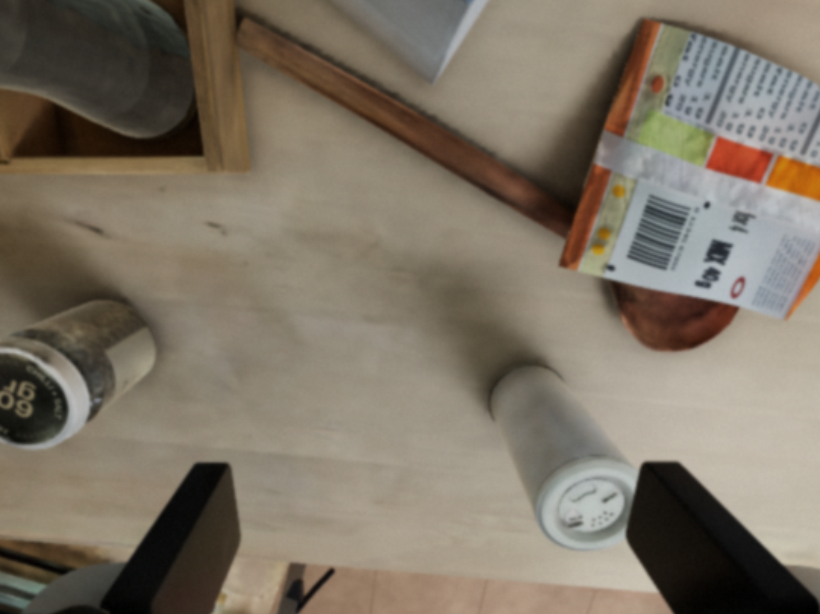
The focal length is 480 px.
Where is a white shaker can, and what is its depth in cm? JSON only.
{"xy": [538, 408], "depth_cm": 25.5}
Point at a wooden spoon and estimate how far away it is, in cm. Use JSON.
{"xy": [325, 75], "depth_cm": 23.7}
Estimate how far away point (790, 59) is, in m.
0.246
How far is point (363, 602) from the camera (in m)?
1.615
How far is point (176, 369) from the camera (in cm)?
30.8
